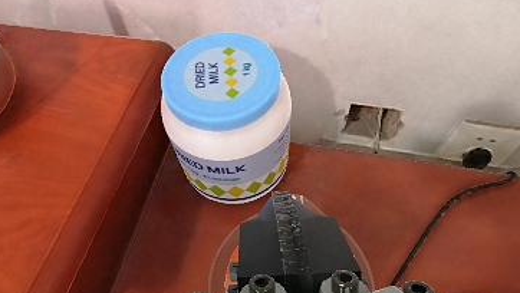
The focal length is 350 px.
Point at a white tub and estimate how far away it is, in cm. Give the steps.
Position in the image: (204, 154)
Endpoints: (175, 153), (290, 133)
Size in pixels = sqrt((290 - 175)**2 + (153 - 133)**2) = 117 px
Real size ~ 12.5 cm
Depth = focal length * real size / size in pixels = 350 * 12.5 / 117 = 37.4 cm
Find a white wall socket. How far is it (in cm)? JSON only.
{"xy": [484, 144], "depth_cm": 49.6}
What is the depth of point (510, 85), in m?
0.416
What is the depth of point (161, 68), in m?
0.391
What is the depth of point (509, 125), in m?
0.463
